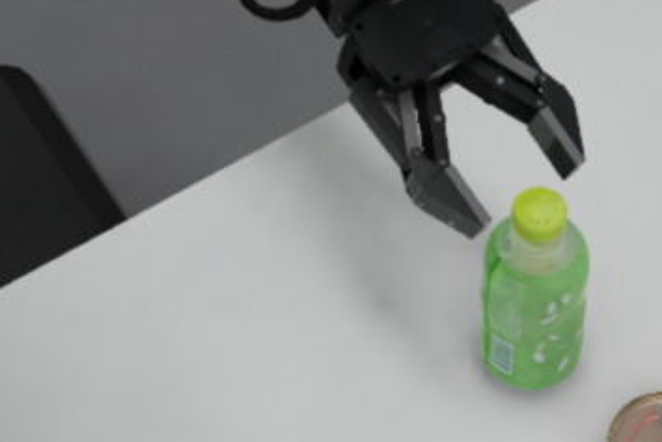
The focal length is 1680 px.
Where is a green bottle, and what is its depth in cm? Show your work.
Pixel: (513, 325)
Endpoints: (479, 298), (585, 307)
Span in pixels = √((585 − 479)² + (307 − 298)²) = 106 px
Real span ≈ 6.2 cm
Distance from the camera = focal length × real span ÷ span in pixels = 1680 × 6.2 ÷ 106 = 98.3 cm
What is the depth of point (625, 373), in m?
1.039
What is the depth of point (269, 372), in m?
1.025
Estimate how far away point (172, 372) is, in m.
1.021
